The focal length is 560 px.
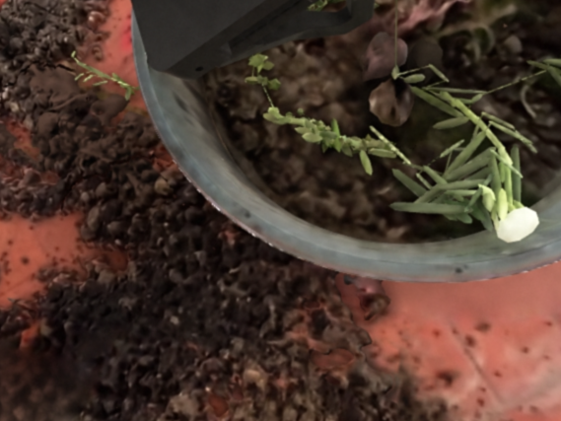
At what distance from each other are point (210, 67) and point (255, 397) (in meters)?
0.204

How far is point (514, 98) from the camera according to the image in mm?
249

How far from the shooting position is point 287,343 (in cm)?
30.2

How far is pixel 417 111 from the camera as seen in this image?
0.837 feet

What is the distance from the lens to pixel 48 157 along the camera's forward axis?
1.136 ft

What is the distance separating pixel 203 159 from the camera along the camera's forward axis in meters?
0.224

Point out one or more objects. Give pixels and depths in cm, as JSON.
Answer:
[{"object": "green plant cutting", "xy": [309, 134], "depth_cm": 21.7}]

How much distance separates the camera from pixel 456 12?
255mm

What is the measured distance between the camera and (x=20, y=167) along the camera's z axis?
35.1 centimetres

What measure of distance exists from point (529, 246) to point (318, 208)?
0.292 feet

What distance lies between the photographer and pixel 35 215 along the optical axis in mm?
342

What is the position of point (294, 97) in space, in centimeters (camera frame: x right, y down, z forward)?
(0.6, -5.4, 26.2)

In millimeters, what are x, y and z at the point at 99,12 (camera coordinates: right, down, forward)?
(-123, -134, 362)

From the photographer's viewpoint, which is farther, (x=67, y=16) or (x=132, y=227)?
(x=67, y=16)

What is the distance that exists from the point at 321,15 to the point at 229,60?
0.053m

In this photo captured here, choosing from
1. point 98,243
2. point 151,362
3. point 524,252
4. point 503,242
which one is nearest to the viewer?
point 524,252

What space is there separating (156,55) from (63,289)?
8.74 inches

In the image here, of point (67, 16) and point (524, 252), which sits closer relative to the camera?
point (524, 252)
